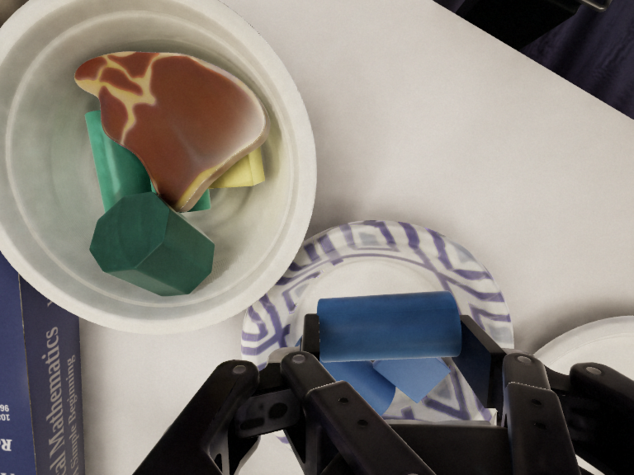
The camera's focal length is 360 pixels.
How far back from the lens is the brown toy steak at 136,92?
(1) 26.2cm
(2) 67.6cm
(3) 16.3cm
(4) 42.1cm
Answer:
(3)
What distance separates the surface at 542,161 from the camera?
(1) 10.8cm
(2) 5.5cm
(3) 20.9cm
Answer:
(3)
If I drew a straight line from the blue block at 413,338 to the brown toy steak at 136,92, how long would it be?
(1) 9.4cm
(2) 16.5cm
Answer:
(2)
